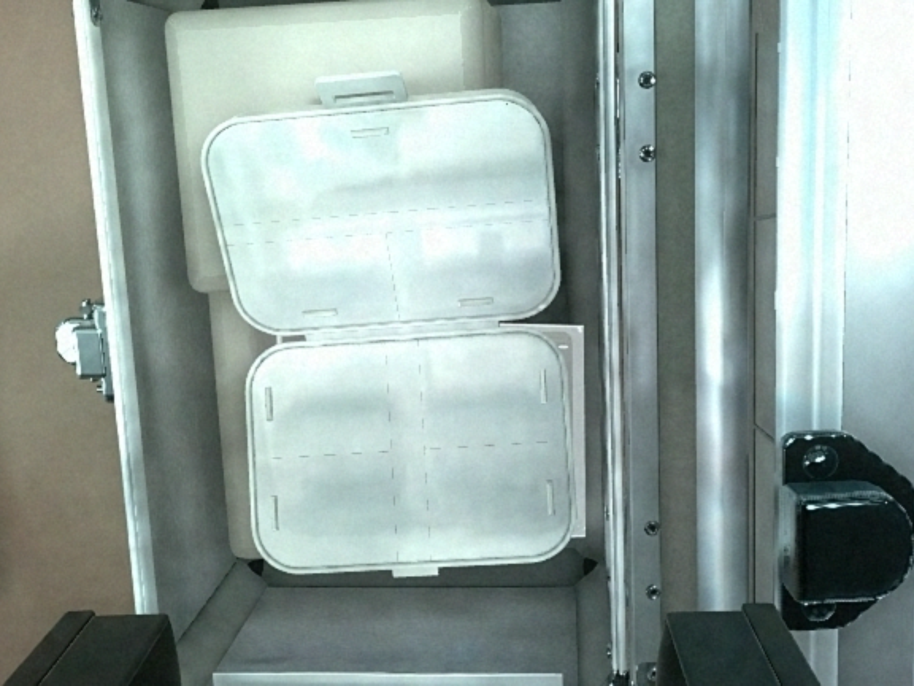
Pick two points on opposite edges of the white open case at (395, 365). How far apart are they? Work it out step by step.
True size ≈ 16.1 cm
Opposite edges: (368, 73), (416, 576)
Apparent size = √((416 − 368)² + (576 − 73)²) = 505 px
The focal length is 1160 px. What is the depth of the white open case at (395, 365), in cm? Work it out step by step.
Depth = focal length × true size ÷ apparent size = 1160 × 16.1 ÷ 505 = 37.0 cm
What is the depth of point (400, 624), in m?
0.443
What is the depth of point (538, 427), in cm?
37.8
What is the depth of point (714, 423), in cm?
33.8
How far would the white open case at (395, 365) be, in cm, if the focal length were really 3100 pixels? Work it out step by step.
Depth = focal length × true size ÷ apparent size = 3100 × 16.1 ÷ 505 = 98.8 cm
